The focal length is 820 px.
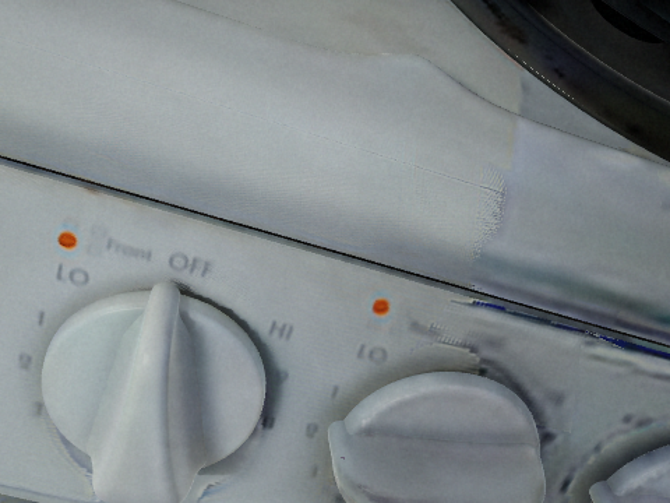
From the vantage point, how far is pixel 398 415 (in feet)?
0.616

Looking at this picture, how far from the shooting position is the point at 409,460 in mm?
187

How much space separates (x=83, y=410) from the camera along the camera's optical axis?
18.3 centimetres

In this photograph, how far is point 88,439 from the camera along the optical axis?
18.7cm

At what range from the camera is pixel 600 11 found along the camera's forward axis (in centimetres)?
33.2

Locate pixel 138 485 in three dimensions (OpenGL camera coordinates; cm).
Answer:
(-4.2, -5.0, -17.3)

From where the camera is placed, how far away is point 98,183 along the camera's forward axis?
0.551 feet

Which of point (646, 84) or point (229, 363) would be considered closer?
point (229, 363)

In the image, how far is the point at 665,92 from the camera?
0.280 meters

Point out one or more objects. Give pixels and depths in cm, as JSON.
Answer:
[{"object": "burner knob", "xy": [197, 373], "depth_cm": 17.9}]

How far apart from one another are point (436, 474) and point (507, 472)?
0.69 inches

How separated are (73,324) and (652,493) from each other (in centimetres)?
14.5

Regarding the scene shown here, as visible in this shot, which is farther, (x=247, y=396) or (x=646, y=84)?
(x=646, y=84)

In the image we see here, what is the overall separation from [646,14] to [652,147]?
3.6 cm

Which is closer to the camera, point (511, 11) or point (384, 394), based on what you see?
point (384, 394)

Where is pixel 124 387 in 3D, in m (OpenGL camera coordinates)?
(-0.044, -0.028, -0.170)

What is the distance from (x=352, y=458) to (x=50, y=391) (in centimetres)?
6.9

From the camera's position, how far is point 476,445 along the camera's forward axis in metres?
0.192
